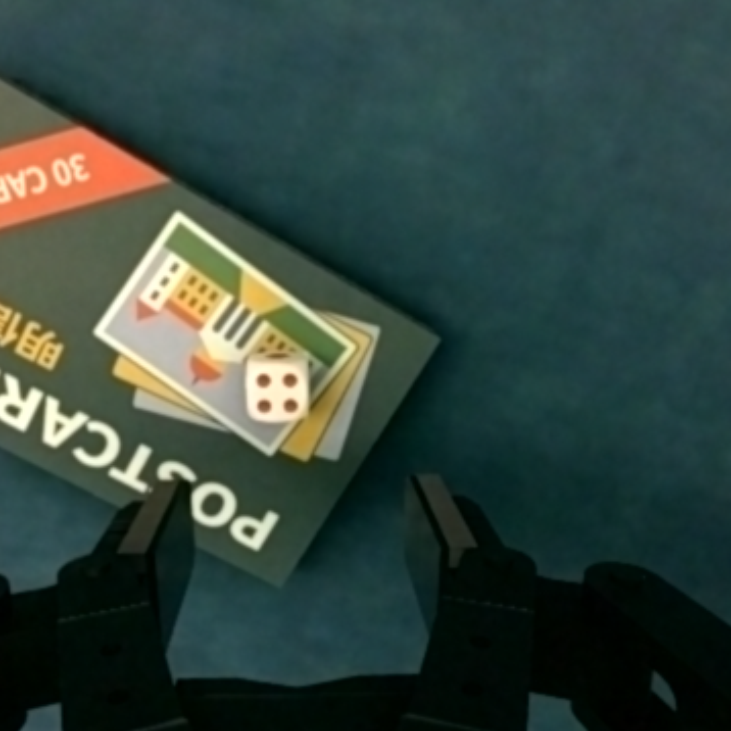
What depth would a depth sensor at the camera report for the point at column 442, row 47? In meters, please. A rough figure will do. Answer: That's 0.21 metres.
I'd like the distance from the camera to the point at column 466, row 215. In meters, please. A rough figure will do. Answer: It's roughly 0.22 metres from the lens.
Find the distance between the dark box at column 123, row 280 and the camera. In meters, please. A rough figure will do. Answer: Looks like 0.19 metres.
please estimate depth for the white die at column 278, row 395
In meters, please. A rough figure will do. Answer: About 0.19 metres.
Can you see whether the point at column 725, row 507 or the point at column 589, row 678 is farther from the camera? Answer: Farther: the point at column 725, row 507
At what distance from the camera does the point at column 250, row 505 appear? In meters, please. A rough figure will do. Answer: It's 0.21 metres away.
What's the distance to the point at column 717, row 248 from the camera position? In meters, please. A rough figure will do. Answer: The depth is 0.22 metres.
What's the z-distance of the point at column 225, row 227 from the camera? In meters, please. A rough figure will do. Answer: Roughly 0.19 metres from the viewpoint.
